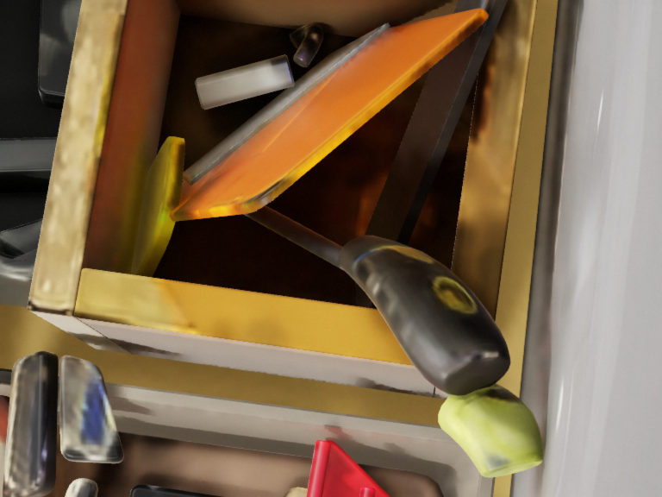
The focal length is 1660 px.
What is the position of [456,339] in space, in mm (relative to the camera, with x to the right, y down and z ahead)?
(33, 24, 441)

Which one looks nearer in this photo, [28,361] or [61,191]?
[61,191]

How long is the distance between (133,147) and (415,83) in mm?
105

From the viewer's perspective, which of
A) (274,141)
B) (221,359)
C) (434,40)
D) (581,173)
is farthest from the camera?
(221,359)

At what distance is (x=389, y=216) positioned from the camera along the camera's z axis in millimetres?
536

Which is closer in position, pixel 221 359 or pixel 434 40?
pixel 434 40

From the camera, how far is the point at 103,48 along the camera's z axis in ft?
1.62

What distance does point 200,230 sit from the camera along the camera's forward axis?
0.57 m

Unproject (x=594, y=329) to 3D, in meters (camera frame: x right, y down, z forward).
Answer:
(0.054, 0.017, 0.343)

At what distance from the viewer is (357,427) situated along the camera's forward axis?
0.52 metres

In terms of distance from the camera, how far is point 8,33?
579 millimetres

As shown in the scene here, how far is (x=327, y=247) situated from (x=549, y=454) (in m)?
0.10

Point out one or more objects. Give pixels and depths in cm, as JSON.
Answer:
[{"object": "silver-grey rounded bar", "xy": [80, 405], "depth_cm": 51.8}, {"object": "shiny dark silver bar", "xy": [36, 394], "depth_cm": 51.8}, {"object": "orange scraper", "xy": [377, 63], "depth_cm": 50.9}, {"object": "small light-grey block", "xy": [269, 72], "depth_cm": 55.6}, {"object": "long grey strip", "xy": [214, 157], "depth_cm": 55.4}]

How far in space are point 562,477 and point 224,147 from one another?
0.708 feet

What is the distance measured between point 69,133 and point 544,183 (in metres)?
0.18

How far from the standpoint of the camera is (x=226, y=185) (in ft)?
1.65

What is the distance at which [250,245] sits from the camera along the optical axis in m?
0.57

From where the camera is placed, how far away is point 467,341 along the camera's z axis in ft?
1.45
